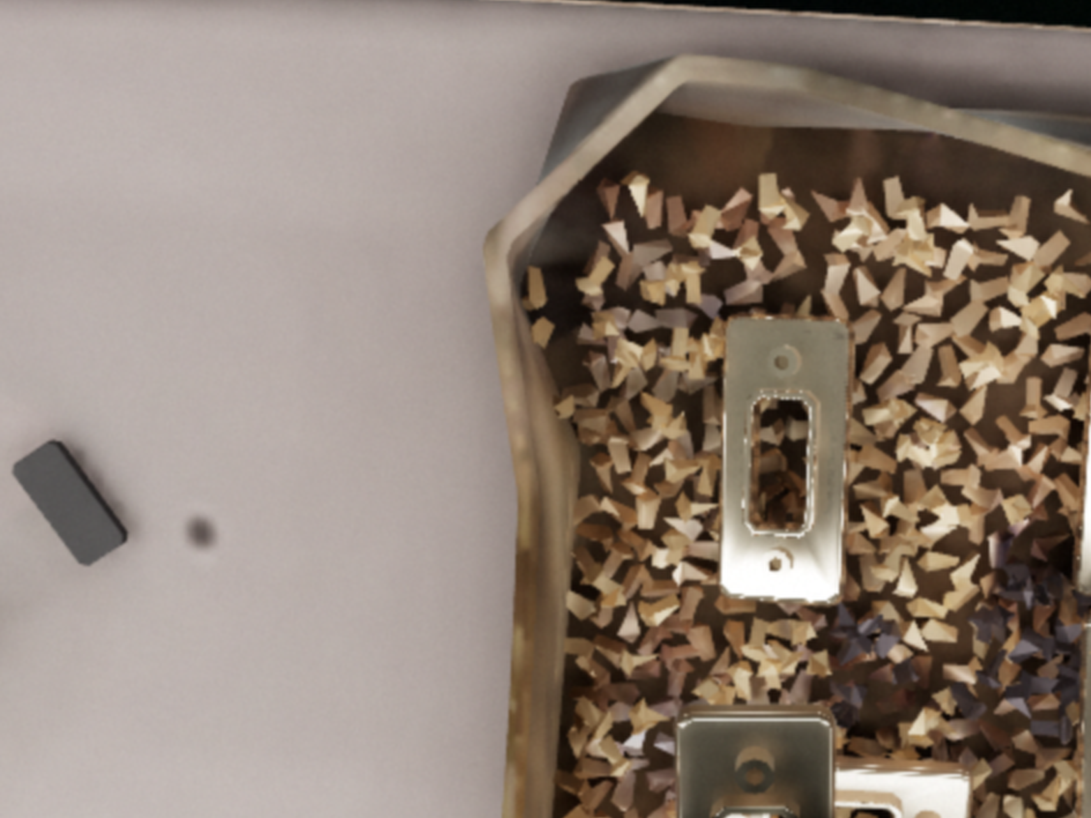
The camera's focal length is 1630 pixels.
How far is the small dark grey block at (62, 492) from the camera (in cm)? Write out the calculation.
Actual size ≈ 1.8 cm
Edge pixels: (32, 451), (108, 554)
Size in pixels = √((108 − 32)² + (554 − 451)²) = 128 px
Distance = focal length × actual size ÷ size in pixels = 1630 × 1.8 ÷ 128 = 22.9 cm
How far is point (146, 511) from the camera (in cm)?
24.1
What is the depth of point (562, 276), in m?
0.23
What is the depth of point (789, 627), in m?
0.23
